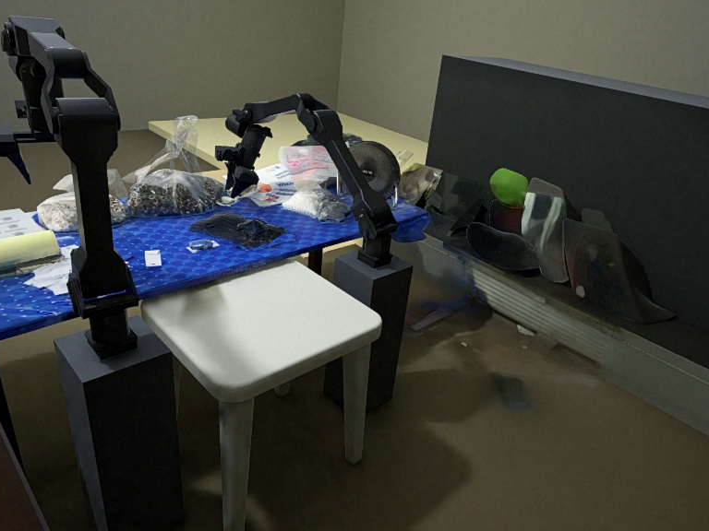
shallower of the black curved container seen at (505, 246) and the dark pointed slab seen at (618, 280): The dark pointed slab.
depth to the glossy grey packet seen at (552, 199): 179 centimeters.
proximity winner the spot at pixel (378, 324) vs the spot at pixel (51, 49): The spot at pixel (51, 49).
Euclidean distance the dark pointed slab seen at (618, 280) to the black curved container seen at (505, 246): 41 centimeters.
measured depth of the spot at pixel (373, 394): 143 centimeters.
